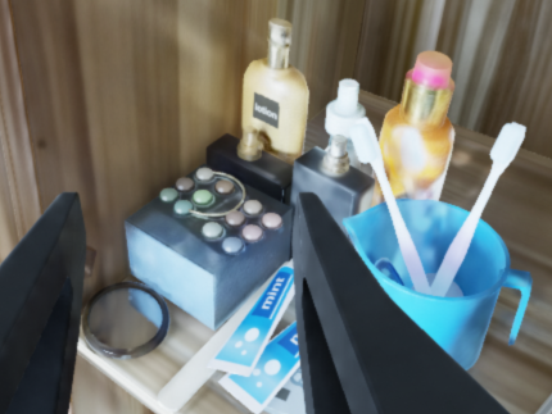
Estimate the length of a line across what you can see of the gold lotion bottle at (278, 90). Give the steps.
True size ≈ 6.1 cm
Endpoints: (242, 88), (309, 93)
Apparent size = √((309 − 242)² + (93 − 88)²) = 67 px
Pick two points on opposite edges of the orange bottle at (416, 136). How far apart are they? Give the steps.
True size ≈ 11.3 cm
Endpoints: (414, 199), (419, 53)
Apparent size = √((419 − 414)² + (199 − 53)²) = 146 px
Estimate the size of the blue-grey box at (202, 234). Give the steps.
True size ≈ 12.0 cm
Endpoints: (151, 199), (267, 279)
Apparent size = √((267 − 151)² + (279 − 199)²) = 141 px
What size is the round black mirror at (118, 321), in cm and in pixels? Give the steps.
True size ≈ 6.9 cm
Endpoints: (82, 321), (169, 321)
Apparent size = 169 − 82 = 87 px
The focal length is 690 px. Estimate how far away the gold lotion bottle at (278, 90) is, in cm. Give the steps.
Distance from the camera = focal length × true size / apparent size = 690 × 6.1 / 67 = 62.8 cm
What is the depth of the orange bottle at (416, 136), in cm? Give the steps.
Distance from the camera = focal length × true size / apparent size = 690 × 11.3 / 146 = 53.4 cm
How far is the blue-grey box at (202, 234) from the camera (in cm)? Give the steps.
Distance from the camera = focal length × true size / apparent size = 690 × 12.0 / 141 = 58.7 cm
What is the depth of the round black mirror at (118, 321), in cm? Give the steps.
Distance from the camera = focal length × true size / apparent size = 690 × 6.9 / 87 = 54.7 cm
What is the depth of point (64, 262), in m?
0.112
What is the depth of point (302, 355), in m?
0.120
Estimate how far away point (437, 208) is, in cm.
53.5
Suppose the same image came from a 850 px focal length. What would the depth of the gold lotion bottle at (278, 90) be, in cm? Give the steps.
Distance from the camera = focal length × true size / apparent size = 850 × 6.1 / 67 = 77.4 cm
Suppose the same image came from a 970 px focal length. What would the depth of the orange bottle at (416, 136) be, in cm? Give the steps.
Distance from the camera = focal length × true size / apparent size = 970 × 11.3 / 146 = 75.1 cm
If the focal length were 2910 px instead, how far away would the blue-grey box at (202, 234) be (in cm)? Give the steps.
Distance from the camera = focal length × true size / apparent size = 2910 × 12.0 / 141 = 247.7 cm
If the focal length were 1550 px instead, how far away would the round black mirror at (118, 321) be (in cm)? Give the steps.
Distance from the camera = focal length × true size / apparent size = 1550 × 6.9 / 87 = 122.9 cm
